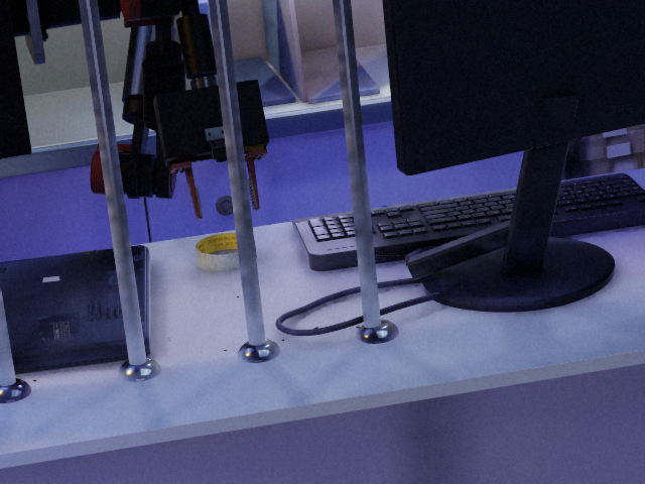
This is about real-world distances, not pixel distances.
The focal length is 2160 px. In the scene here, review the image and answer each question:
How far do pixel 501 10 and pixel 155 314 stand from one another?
1.996 ft

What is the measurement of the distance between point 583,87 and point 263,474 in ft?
1.966

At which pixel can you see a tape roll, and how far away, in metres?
[214,244], 2.947 metres

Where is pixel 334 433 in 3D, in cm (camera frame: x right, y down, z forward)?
(1.4, 22.5, 254.3)

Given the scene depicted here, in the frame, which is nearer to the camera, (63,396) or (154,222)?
(63,396)

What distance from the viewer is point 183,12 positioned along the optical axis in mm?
2923

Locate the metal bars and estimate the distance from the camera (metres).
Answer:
[135,367], 2.579 metres

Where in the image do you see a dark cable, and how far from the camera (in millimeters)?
(282, 317), 2680 millimeters

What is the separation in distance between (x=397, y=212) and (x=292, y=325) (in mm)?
343

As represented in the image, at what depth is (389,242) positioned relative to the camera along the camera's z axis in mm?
2856

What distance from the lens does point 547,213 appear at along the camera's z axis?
8.753 feet

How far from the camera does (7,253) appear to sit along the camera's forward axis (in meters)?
4.058

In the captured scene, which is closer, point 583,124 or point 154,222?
point 583,124

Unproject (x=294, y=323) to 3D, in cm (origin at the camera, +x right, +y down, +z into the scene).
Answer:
(-3.5, 10.1, 269.4)

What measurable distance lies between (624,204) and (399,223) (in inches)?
11.95

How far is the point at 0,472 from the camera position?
2487mm

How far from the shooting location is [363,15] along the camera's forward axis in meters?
4.418

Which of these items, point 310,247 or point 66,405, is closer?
point 66,405

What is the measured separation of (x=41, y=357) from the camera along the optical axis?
2.619 metres

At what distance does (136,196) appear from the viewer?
304.3cm
